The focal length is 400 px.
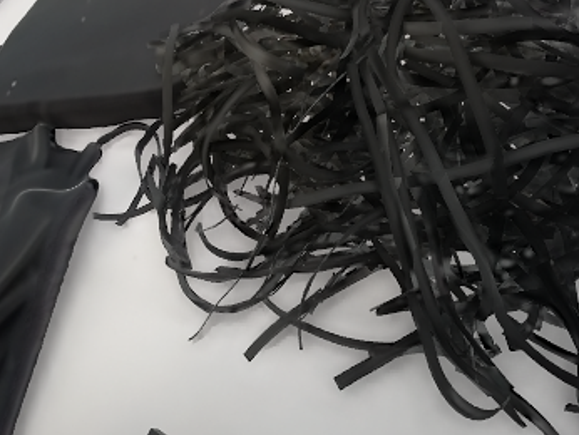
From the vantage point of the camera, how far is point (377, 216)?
258 millimetres

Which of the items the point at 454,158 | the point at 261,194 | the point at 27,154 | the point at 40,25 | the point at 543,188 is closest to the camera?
the point at 543,188

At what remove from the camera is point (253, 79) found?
31.1 centimetres

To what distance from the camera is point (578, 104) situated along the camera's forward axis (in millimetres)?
285

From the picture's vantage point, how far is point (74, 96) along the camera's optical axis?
0.51 m

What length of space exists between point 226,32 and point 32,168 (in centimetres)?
31.5

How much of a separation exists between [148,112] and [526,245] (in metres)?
0.41

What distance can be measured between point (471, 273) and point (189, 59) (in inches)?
11.67

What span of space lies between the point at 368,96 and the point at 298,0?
0.337 feet

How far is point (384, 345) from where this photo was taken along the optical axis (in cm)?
25.3

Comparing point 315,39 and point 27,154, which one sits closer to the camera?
point 315,39

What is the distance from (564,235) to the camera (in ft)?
0.81

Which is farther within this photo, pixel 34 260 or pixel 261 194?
pixel 34 260

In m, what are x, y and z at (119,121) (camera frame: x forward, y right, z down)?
(0.492, -0.204, -0.115)

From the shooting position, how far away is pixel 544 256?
0.793 ft

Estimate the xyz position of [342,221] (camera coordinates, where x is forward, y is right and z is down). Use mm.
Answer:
(296, 40, 4)

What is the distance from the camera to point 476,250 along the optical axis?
238 millimetres
